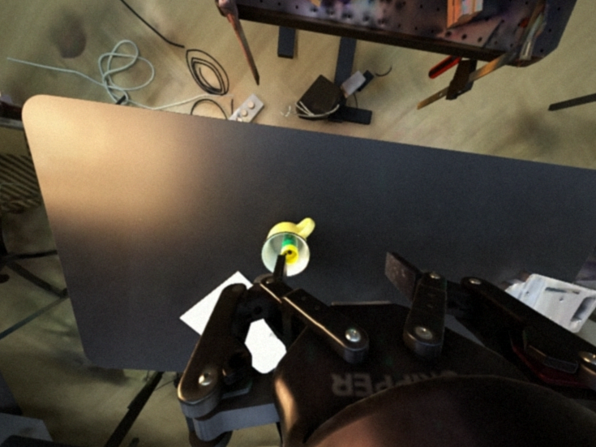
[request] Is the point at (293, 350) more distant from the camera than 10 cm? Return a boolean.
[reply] False
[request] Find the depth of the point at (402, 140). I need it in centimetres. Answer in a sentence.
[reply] Measured from the camera, the point at (402, 140) is 106.1 cm away.
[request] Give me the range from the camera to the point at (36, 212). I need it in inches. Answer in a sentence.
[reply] The point at (36, 212) sits 44.0 in from the camera.
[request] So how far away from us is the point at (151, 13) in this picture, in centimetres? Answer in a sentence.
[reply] The point at (151, 13) is at a depth of 86.3 cm.
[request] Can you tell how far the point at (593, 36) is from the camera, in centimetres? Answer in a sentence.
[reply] Measured from the camera, the point at (593, 36) is 94.2 cm away.
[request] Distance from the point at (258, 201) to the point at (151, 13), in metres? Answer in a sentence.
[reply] The estimated distance from the point at (258, 201) to the point at (151, 13) is 1.233 m.
